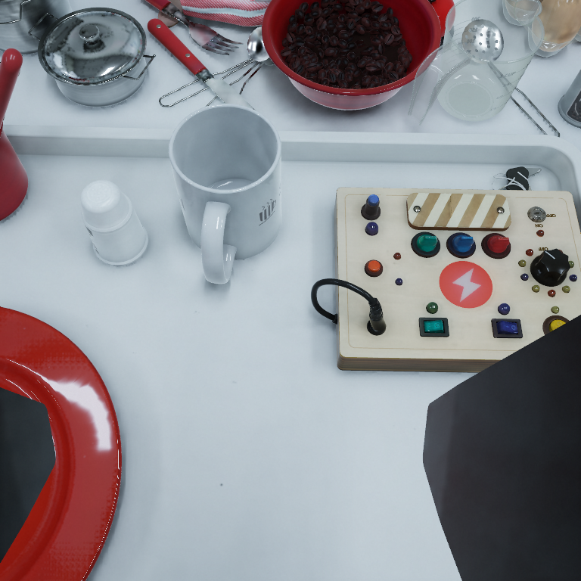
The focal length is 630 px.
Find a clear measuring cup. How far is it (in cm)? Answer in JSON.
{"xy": [448, 75], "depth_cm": 51.5}
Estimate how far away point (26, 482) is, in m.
0.094
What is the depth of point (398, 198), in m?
0.513
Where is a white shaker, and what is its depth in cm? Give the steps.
Pixel: (119, 232)
Edges: (87, 231), (136, 213)
Span in the image = sqrt((136 - 87)**2 + (231 - 213)**2) = 52 px
Real span ~ 3.9 cm
Distance from the camera = focal length * real span / span in the image = 630 * 3.9 / 52 = 47.2 cm
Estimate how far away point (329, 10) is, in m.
0.615
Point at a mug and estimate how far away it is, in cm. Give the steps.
Pixel: (235, 145)
Edges: (213, 104), (251, 257)
Span in the image = sqrt((251 - 213)**2 + (257 - 104)**2) = 158 px
Real span ~ 12.3 cm
Distance from the camera = focal length * real span / span in the image = 630 * 12.3 / 158 = 49.0 cm
